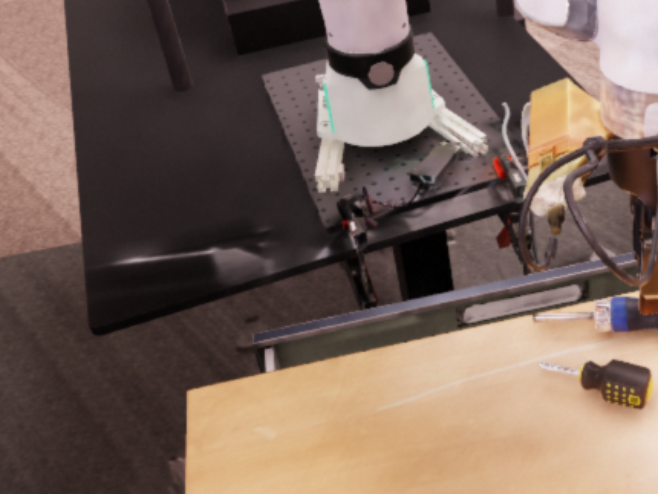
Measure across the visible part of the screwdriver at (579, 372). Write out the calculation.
Real span ≈ 9.9 cm
Endpoints: (538, 362), (651, 390)
Span in the image = √((651 − 538)² + (390 − 362)²) = 116 px
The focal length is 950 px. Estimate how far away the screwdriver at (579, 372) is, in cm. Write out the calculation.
Depth = focal length × real span / span in the image = 950 × 9.9 / 116 = 81.1 cm
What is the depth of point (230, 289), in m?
1.183
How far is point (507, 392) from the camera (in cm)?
82.0
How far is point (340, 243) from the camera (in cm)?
122.7
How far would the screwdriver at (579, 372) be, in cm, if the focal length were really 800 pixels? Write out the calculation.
Depth = focal length × real span / span in the image = 800 × 9.9 / 116 = 68.3 cm
